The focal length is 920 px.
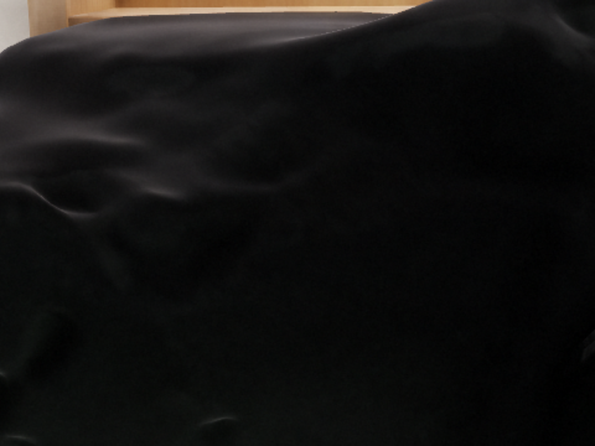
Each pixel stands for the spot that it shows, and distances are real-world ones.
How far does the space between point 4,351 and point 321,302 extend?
0.03 meters

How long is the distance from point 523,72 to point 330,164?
19 millimetres

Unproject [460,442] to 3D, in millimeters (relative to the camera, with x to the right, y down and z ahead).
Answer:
(16, 21, 90)

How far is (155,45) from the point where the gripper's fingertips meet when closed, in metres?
0.04

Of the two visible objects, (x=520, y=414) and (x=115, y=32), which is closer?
(x=520, y=414)

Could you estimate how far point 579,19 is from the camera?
9.0cm

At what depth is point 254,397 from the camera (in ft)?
0.27

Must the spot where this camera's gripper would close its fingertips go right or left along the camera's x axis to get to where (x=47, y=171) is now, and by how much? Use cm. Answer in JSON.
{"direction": "left", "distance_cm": 1.9}

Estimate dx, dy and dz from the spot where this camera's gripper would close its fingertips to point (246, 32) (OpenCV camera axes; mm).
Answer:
(-3, -43, 9)

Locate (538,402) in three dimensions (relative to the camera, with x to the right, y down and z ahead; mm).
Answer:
(22, 17, 85)

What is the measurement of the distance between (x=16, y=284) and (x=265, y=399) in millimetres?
24

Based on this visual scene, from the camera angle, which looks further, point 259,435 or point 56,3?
point 56,3

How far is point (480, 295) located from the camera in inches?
3.29

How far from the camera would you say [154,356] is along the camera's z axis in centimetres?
8.0

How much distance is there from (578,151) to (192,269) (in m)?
0.04

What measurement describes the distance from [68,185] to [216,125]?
1.7 centimetres

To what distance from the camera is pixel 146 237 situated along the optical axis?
0.08 m

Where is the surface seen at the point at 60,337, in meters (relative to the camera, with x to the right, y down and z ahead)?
(-0.021, 0.010, 0.081)

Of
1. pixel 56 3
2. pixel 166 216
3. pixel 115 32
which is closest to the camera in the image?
pixel 166 216

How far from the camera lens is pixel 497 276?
0.274 feet

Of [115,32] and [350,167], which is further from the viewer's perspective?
[115,32]

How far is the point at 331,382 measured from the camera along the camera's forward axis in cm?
8.4

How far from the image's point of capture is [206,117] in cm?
9.5

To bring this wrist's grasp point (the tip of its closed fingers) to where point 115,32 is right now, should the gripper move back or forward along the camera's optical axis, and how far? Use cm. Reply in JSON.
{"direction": "forward", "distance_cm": 1.9}

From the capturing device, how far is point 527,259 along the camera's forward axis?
0.275 feet

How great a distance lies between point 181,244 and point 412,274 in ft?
0.07

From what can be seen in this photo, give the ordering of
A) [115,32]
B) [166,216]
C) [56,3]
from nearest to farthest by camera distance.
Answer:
[166,216], [115,32], [56,3]
